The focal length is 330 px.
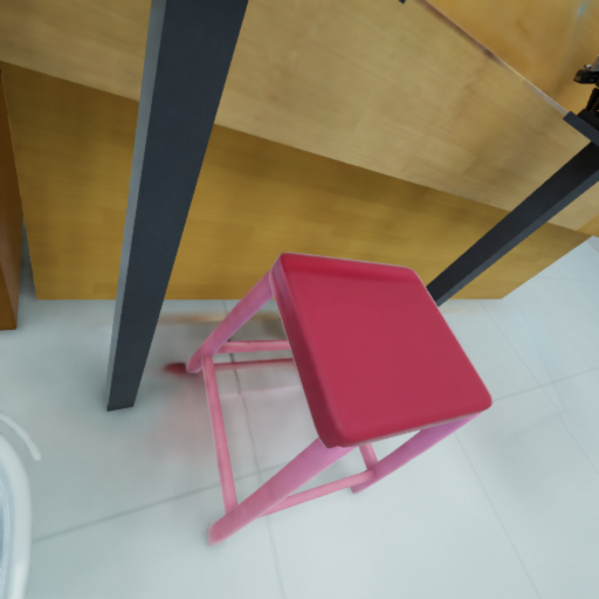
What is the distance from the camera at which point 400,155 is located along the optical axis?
52.6 cm

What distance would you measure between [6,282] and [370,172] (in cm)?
65.3

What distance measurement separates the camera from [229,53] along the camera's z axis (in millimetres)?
207

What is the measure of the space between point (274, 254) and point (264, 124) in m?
0.375

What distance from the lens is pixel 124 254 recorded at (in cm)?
33.9

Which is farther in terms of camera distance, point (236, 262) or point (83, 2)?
point (236, 262)

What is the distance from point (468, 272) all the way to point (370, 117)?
0.384 meters

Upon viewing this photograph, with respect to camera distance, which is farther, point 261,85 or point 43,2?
point 261,85

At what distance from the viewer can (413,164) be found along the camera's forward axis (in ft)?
1.810

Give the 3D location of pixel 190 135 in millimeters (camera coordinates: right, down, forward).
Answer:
(-79, -119, 240)

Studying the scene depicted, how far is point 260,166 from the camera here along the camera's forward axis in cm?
56.5

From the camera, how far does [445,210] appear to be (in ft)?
2.785

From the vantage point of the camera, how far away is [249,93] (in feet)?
1.233

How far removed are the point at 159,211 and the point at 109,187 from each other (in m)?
0.298

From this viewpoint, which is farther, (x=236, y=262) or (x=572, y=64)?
(x=572, y=64)

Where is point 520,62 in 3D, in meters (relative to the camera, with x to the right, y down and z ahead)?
(0.513, -0.551, 0.771)

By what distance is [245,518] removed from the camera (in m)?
0.450

